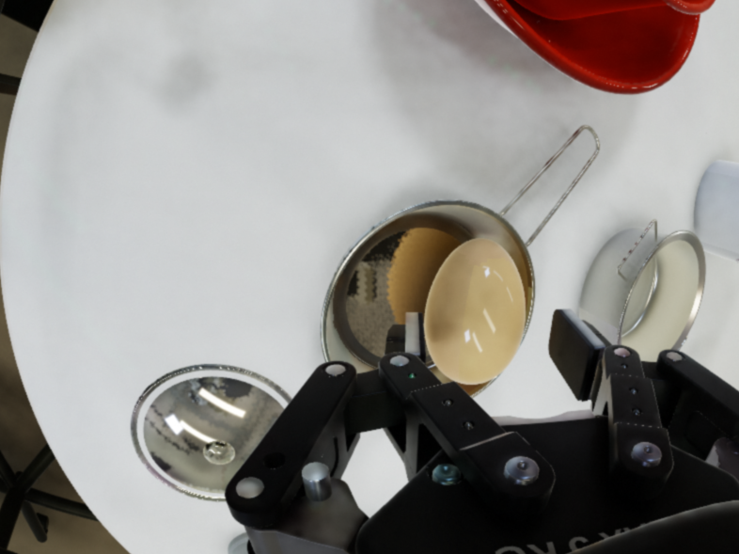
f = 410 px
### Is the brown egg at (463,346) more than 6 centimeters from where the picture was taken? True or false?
true

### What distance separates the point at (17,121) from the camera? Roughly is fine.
It's roughly 12 centimeters from the lens.

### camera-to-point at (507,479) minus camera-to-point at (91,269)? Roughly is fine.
My estimate is -8 centimeters.

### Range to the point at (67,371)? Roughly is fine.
Estimated at 15 centimeters.

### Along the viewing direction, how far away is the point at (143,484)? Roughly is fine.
I'd say 18 centimeters.

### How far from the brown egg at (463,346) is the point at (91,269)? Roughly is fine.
About 16 centimeters apart.

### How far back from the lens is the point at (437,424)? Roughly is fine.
Somewhere near 8 centimeters.

